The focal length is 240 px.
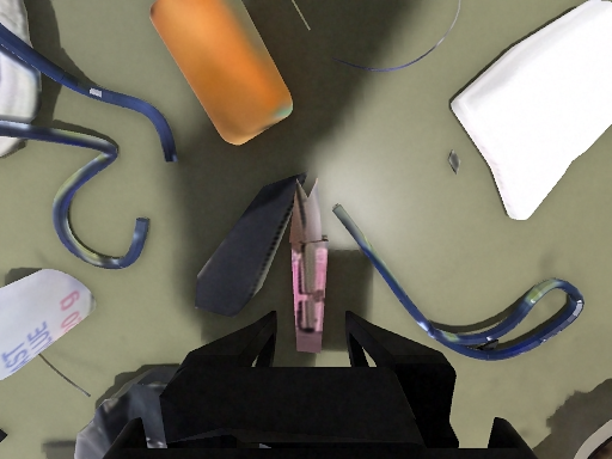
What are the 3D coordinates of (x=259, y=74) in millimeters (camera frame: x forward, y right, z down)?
(107, -21, -70)

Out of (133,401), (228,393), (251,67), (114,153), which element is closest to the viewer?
(228,393)

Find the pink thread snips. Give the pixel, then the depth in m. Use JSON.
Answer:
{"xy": [304, 264], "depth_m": 0.143}

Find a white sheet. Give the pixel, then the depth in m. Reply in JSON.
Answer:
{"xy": [556, 85], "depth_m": 0.118}

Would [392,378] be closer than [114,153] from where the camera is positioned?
Yes

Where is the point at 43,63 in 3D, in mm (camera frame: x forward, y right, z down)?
(104, -116, -73)

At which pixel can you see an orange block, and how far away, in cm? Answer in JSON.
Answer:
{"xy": [239, 78], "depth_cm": 10.8}

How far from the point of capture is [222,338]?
0.10 meters

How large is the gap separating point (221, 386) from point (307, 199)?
0.313 ft

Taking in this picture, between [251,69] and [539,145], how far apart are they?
0.15 metres

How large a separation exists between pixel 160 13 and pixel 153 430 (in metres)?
0.22

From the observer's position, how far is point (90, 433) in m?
0.15

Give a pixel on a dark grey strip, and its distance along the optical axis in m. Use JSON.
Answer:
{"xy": [232, 257], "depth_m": 0.148}

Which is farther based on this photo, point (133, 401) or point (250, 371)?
point (133, 401)

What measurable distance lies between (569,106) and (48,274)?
0.31 m

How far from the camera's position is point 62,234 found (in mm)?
142

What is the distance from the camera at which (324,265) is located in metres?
0.14

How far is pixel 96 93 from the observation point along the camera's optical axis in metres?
0.12

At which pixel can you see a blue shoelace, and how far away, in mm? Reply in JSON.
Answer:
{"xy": [502, 354], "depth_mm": 159}

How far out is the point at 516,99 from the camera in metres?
0.12

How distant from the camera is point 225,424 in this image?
0.204ft

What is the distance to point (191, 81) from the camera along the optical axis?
0.358 feet
